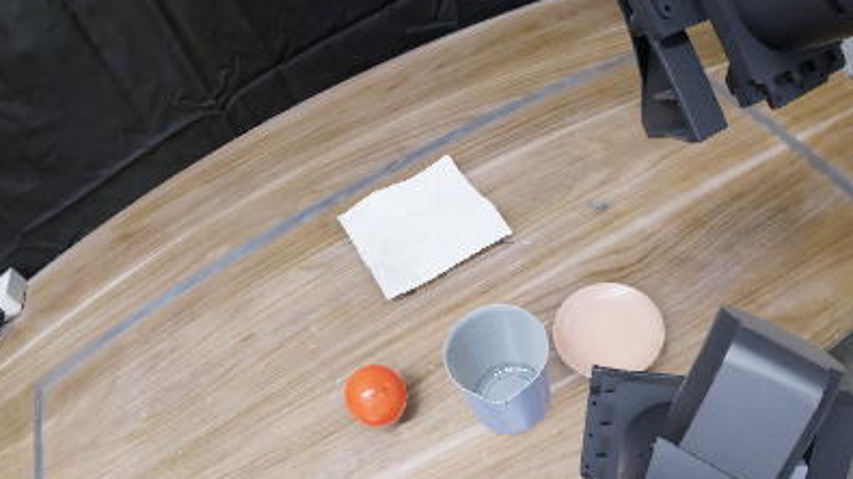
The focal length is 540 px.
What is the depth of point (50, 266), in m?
0.739
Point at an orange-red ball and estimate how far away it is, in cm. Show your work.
Location: (366, 391)
Endpoints: (375, 364), (375, 427)
Size in pixels = 427 - 364 = 63 px
Real size ≈ 5.3 cm
Distance = focal length · real size / size in pixels = 540 · 5.3 / 63 = 45.4 cm
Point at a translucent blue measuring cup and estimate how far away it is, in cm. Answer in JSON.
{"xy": [517, 344], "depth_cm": 44.8}
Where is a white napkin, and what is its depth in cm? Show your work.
Location: (404, 221)
Endpoints: (362, 258), (476, 192)
Size in pixels = √((476 - 362)² + (258 - 192)²) = 132 px
Real size ≈ 14.8 cm
Distance = focal length · real size / size in pixels = 540 · 14.8 / 132 = 60.5 cm
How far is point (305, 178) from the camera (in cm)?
68.8
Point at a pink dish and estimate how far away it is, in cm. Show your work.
Location: (616, 339)
Endpoints: (553, 335), (662, 321)
Size in pixels = √((662 - 553)² + (335 - 321)²) = 110 px
Real size ≈ 10.1 cm
Distance = focal length · real size / size in pixels = 540 · 10.1 / 110 = 49.6 cm
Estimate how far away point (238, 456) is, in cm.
48.6
